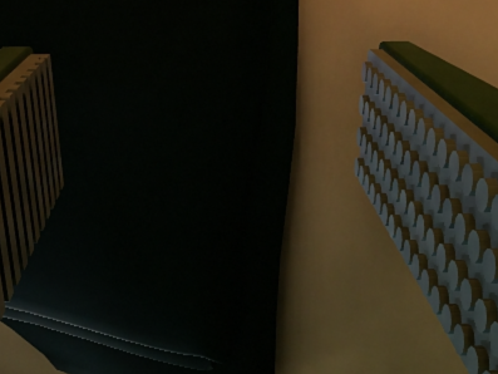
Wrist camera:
Which way should the end effector shift to line up with the point at (305, 67), left or right?
Right
Up or down in the image to point at the point at (235, 6)?
Up
What's the approach-axis offset to the point at (305, 67) from the fingertips? No need to be exact.
Approx. 3 cm
5 cm forward along the gripper axis — would that still leave it short of the point at (235, 6)?
No
